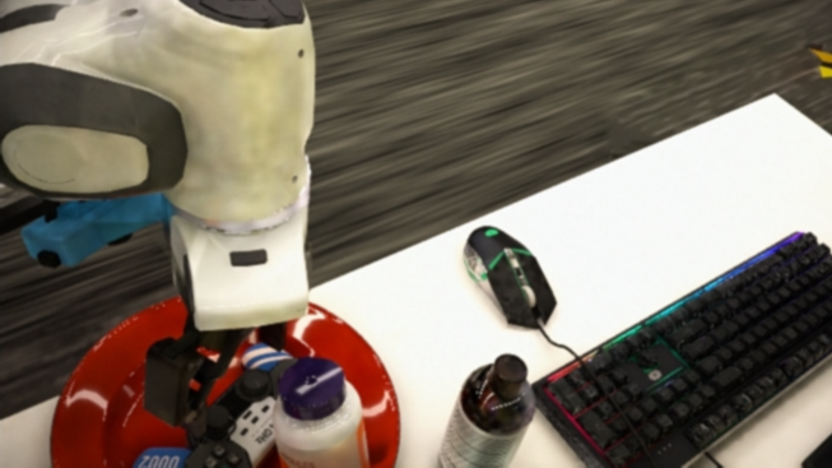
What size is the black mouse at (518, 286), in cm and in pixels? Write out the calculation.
Actual size ≈ 11.8 cm
Opposite edges: (473, 230), (547, 322)
Apparent size = sqrt((547 - 473)^2 + (322 - 230)^2) = 118 px
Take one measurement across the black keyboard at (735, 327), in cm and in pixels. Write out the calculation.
Actual size ≈ 14.0 cm
Opposite edges: (704, 283), (782, 393)
Apparent size = sqrt((782 - 704)^2 + (393 - 283)^2) = 135 px
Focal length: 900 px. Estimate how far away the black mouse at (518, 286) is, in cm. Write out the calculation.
Distance from the camera = focal length * actual size / apparent size = 900 * 11.8 / 118 = 90.0 cm
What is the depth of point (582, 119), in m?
2.42
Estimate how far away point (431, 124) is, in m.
2.25
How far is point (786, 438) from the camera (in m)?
0.84
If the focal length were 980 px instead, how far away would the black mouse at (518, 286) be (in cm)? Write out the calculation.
Distance from the camera = focal length * actual size / apparent size = 980 * 11.8 / 118 = 98.0 cm
